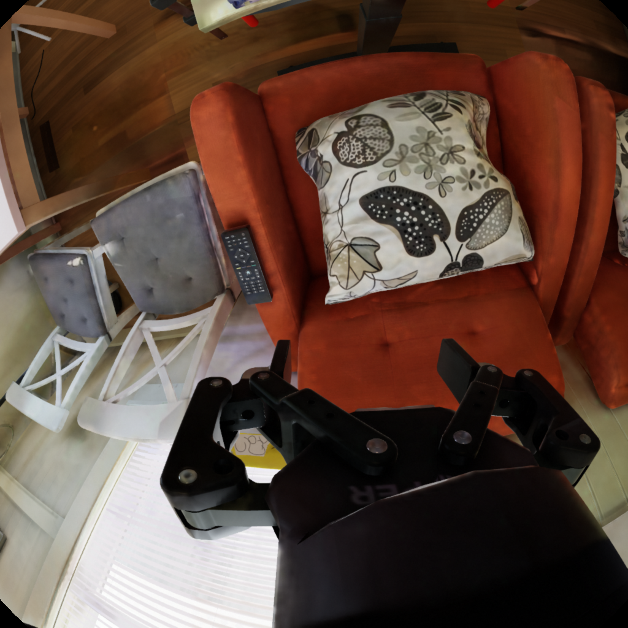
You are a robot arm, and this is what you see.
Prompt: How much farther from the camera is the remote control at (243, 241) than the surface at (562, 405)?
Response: 16.6 inches

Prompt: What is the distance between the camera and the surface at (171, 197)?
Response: 26.0 inches

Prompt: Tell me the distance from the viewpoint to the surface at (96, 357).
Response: 37.2 inches

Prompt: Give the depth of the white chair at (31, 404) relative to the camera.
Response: 29.0 inches

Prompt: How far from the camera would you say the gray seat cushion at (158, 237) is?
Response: 28.6 inches

